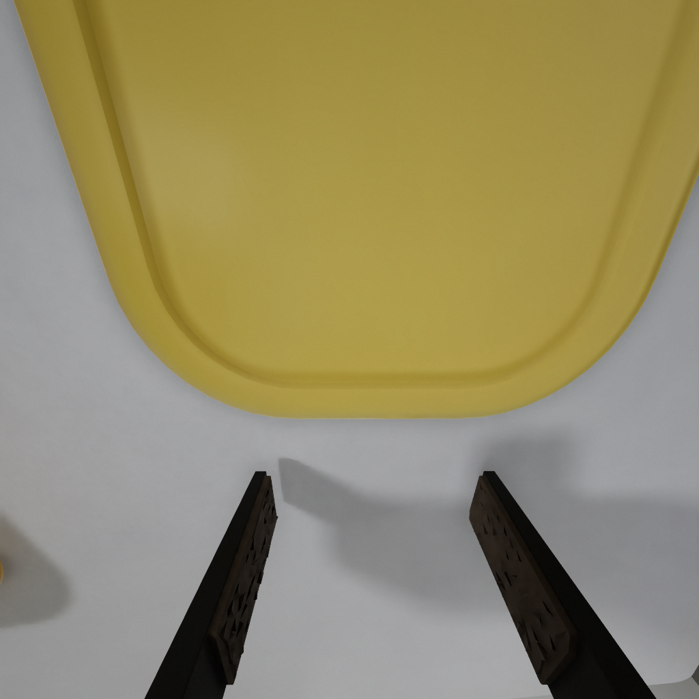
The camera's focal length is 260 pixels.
(1) Estimate the distance from the camera to pixel (201, 155).
[A] 10.6 cm
[B] 6.8 cm
Solution: [B] 6.8 cm
(2) For this image, determine the depth of pixel (219, 112).
[A] 29.0 cm
[B] 13.7 cm
[C] 6.5 cm
Solution: [C] 6.5 cm
(3) How far away does pixel (532, 530) sit from the point where this was shot?
[A] 8.0 cm
[B] 3.9 cm
[C] 16.7 cm
Solution: [A] 8.0 cm
(4) Find the distance between pixel (510, 308) and the camera.
[A] 4.3 cm
[B] 2.2 cm
[C] 16.1 cm
[D] 8.3 cm
Solution: [D] 8.3 cm
(5) Could you work out the distance between pixel (510, 308) and pixel (188, 192)?
[A] 14.8 cm
[B] 9.9 cm
Solution: [B] 9.9 cm
(6) depth of pixel (184, 375)
[A] 13.5 cm
[B] 8.9 cm
Solution: [B] 8.9 cm
